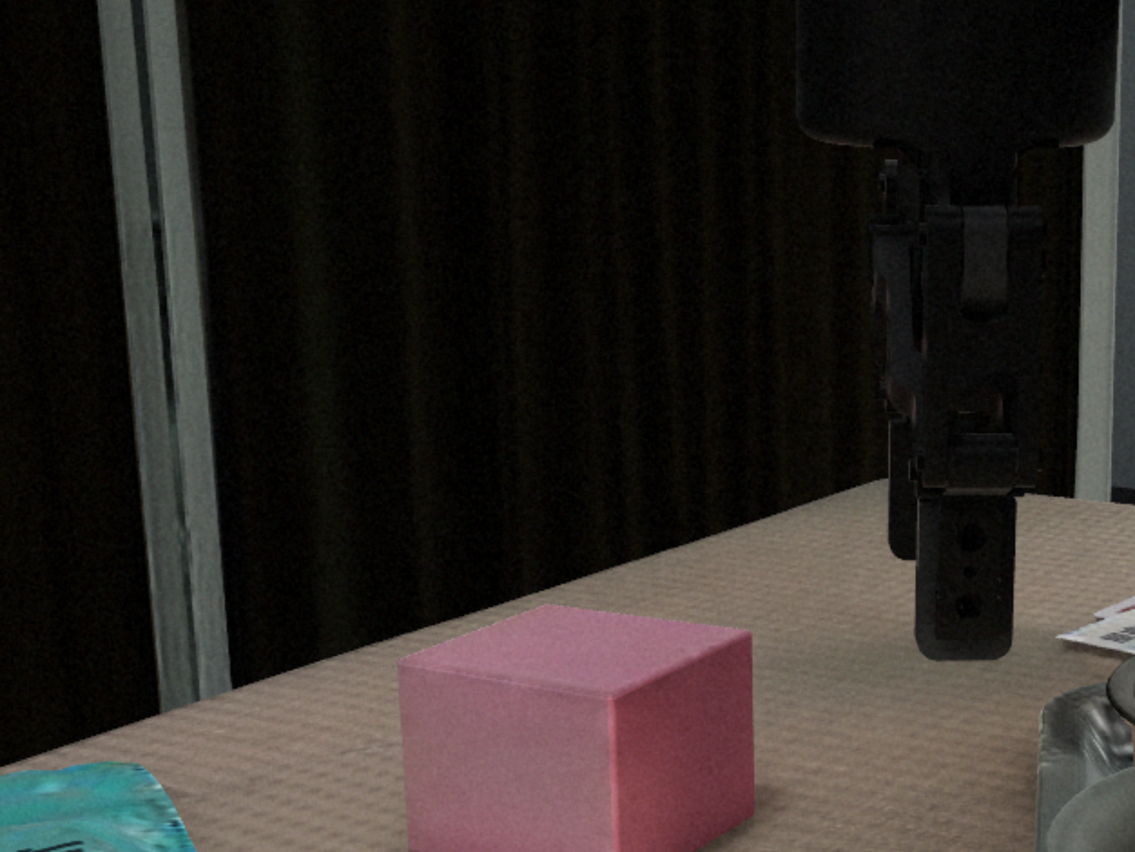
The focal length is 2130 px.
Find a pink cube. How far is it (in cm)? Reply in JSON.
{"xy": [651, 771], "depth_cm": 56.4}
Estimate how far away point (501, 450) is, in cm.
134.7
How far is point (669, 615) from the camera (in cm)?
84.2
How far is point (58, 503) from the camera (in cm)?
115.3
